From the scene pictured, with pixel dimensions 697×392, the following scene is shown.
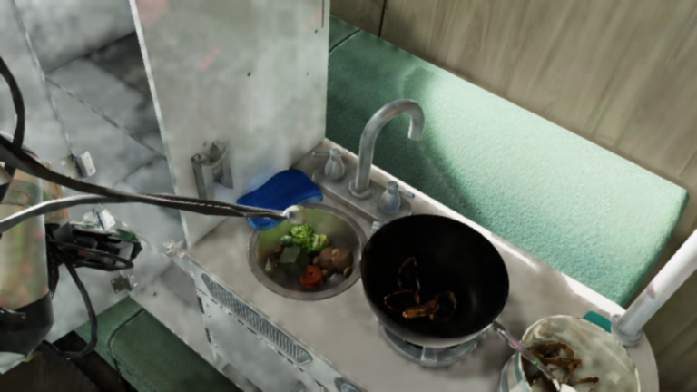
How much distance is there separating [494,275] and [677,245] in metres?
0.64

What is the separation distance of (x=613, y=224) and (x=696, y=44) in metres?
0.32

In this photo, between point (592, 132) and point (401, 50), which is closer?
point (592, 132)

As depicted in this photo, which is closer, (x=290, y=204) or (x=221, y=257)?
(x=221, y=257)

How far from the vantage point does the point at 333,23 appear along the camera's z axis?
1.32m

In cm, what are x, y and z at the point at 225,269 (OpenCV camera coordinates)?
(-16.1, 9.7, 75.3)

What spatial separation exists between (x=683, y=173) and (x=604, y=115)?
17.2cm

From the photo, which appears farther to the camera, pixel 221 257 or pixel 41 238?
pixel 221 257

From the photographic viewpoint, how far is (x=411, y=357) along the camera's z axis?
0.68 m

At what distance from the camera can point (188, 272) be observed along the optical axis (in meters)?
0.85

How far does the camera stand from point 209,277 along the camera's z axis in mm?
777

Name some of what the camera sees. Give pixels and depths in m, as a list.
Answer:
- ladle (515, 345): 0.597 m
- dark green cube (296, 257): 0.797 m
- curled brown strip (436, 318): 0.674 m

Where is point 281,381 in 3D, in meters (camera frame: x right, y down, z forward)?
(-0.097, 0.270, 0.837)

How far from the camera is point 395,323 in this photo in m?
0.61

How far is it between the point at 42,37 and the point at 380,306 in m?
0.54

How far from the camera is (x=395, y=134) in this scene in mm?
1164

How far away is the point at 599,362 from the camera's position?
0.65 metres

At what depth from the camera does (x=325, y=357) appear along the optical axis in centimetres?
67.9
